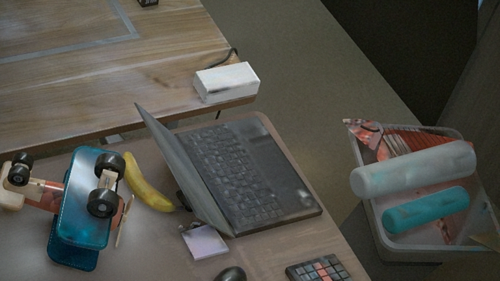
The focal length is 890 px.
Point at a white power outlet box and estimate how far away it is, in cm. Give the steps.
Pixel: (227, 85)
Edge pixels: (195, 89), (257, 75)
Apparent size = √((257 - 195)² + (89 - 75)²) = 64 px
Physical size ≈ 14.9 cm
Distance from the camera = focal length × physical size / apparent size = 890 × 14.9 / 64 = 207.2 cm
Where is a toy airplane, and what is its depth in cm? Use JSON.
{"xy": [72, 243], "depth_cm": 166.8}
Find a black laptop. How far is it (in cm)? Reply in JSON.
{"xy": [252, 184], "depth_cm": 195.1}
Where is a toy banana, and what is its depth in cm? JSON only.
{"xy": [131, 179], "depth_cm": 187.9}
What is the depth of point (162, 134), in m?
1.871
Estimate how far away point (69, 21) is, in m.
2.167
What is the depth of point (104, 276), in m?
1.736
